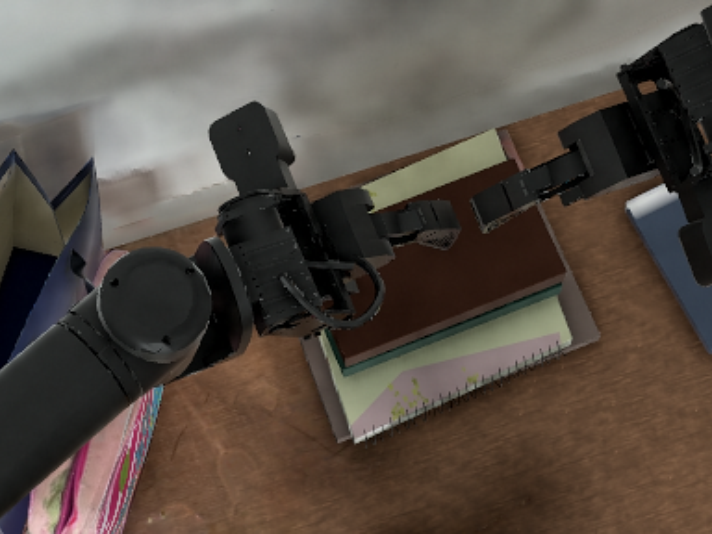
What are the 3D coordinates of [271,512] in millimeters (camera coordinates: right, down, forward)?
(-69, 201, 1843)

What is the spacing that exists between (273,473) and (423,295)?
195 mm

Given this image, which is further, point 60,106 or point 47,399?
point 60,106

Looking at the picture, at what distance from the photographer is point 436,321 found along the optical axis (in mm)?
1811

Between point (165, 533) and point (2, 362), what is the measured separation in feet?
0.659

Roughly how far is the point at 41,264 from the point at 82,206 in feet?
0.606

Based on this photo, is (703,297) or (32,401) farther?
(703,297)

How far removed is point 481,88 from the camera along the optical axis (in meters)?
1.936

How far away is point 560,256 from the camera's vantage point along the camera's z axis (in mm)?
1900

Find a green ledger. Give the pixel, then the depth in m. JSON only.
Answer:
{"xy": [414, 347], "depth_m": 1.845}

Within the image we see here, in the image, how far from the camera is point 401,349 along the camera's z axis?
1.835 metres

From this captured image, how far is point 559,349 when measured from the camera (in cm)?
185.4

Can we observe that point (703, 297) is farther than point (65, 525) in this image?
Yes

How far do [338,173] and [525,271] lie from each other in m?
0.262

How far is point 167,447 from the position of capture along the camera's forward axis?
1860 mm

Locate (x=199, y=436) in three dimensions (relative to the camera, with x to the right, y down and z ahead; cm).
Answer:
(-13.0, 14.1, 186.3)

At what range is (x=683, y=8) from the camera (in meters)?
1.913

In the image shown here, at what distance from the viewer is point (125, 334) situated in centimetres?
147.5
